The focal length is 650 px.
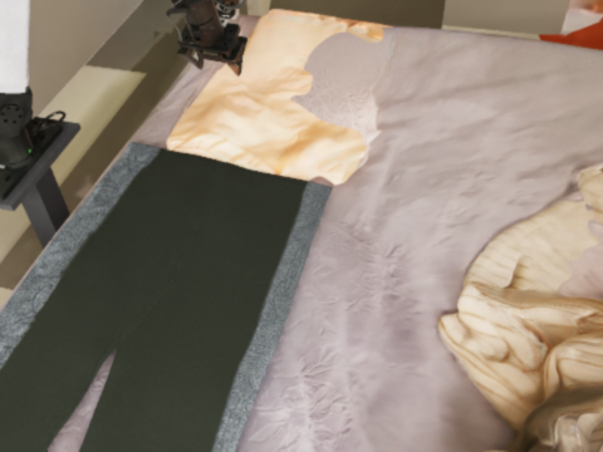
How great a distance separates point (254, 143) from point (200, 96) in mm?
184

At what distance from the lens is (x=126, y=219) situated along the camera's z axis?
997mm

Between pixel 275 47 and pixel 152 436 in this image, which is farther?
pixel 275 47

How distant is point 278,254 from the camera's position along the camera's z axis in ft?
3.133

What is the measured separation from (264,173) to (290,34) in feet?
1.483

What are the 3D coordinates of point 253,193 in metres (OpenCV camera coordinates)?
(-0.079, -0.052, 1.047)

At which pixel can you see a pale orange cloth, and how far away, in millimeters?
(315, 147), 1119 millimeters

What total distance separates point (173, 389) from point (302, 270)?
0.836ft

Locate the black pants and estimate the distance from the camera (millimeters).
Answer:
(185, 363), 817 millimeters

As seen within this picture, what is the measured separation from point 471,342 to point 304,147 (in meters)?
0.453

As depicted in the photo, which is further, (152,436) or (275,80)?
(275,80)

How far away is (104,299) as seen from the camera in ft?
2.898

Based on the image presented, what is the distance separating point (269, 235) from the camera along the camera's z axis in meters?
0.982

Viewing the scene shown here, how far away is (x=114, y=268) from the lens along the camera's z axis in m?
0.924

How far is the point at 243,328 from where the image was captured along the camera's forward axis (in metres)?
0.859

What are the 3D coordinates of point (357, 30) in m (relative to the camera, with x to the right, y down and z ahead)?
(0.119, -0.418, 1.391)

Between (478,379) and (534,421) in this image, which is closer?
(534,421)

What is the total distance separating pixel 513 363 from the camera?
80.2 centimetres

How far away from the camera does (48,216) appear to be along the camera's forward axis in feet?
3.826
